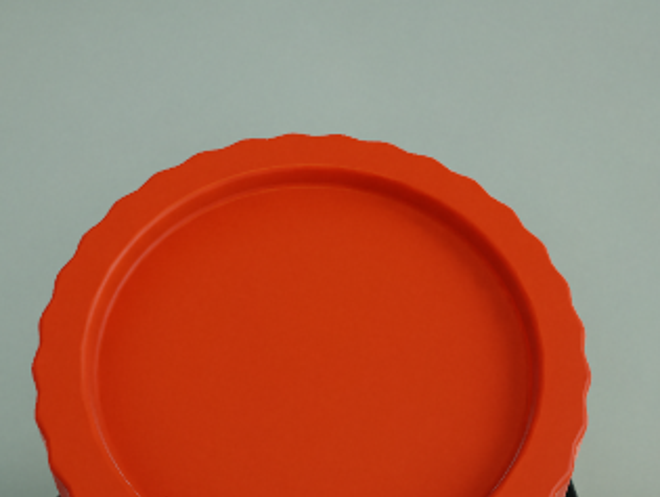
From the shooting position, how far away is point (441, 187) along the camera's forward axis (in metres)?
0.12

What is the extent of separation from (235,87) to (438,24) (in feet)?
0.14

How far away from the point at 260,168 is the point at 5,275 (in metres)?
0.10

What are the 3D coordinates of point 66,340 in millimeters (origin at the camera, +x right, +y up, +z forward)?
(-25, -9, 107)

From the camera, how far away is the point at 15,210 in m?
0.21

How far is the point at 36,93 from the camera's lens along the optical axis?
21.8 cm

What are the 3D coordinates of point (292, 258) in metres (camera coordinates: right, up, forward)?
(-0.004, -0.001, 0.115)

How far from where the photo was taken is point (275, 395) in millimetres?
107

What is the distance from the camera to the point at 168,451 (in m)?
0.10

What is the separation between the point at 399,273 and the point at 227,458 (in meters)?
0.03

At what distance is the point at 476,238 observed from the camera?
0.376ft

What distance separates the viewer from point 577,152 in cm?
20.7

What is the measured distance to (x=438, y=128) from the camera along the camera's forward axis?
0.689 ft

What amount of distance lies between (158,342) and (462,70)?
0.12 metres

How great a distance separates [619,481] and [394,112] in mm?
78

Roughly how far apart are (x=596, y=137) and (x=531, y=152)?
0.041ft

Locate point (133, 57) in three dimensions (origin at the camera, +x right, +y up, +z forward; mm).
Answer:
(-38, 37, 220)

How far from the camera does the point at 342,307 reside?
112mm
